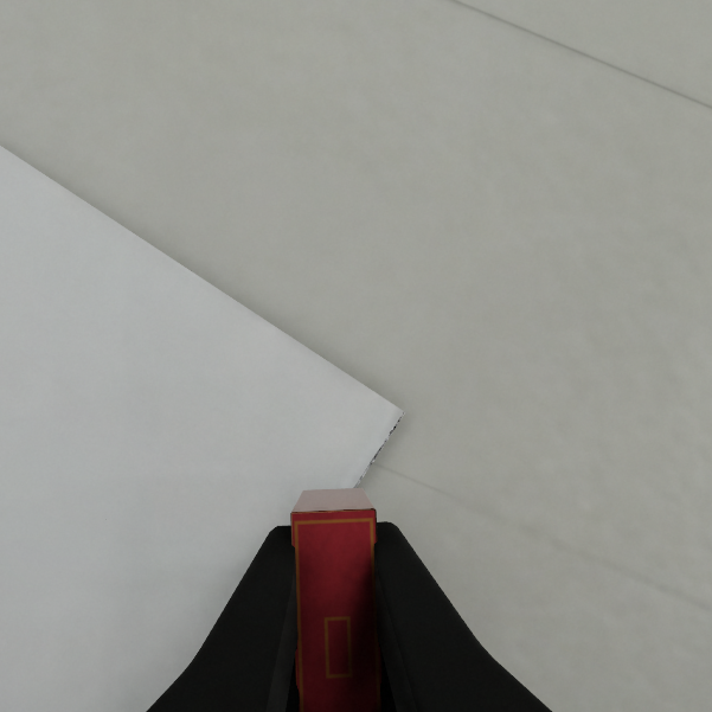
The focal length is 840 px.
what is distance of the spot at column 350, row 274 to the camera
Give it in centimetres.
16.5 cm
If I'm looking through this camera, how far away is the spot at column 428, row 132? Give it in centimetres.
16.6 cm
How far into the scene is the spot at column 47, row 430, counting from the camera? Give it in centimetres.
16.0 cm
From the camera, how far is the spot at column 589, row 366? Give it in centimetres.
16.5 cm
